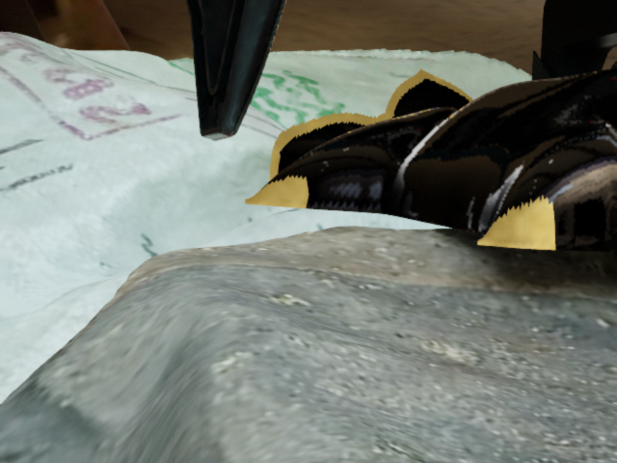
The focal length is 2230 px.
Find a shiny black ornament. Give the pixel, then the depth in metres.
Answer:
(539,186), 0.423 metres

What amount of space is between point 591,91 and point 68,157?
22.52 inches

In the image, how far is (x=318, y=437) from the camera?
0.366m

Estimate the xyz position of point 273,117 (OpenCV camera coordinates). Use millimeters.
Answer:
(-19, -60, 1179)

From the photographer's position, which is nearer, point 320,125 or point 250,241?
point 320,125

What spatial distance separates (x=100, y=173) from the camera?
101.1 centimetres

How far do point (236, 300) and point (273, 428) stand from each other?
45 mm

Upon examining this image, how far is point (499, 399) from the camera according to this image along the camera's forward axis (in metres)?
0.395

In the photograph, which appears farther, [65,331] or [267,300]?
[65,331]

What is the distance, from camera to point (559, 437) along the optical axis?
38.5cm

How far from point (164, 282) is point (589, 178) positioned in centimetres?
8.4

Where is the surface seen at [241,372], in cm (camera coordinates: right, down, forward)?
(-1.2, 2.4, 38.4)

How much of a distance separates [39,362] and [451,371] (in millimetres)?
510

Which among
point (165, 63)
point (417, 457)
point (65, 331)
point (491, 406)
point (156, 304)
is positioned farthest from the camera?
point (165, 63)

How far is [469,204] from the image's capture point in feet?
1.481

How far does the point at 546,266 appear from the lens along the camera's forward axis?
1.487 feet

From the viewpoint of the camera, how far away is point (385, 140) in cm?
48.9

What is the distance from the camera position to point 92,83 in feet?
3.507
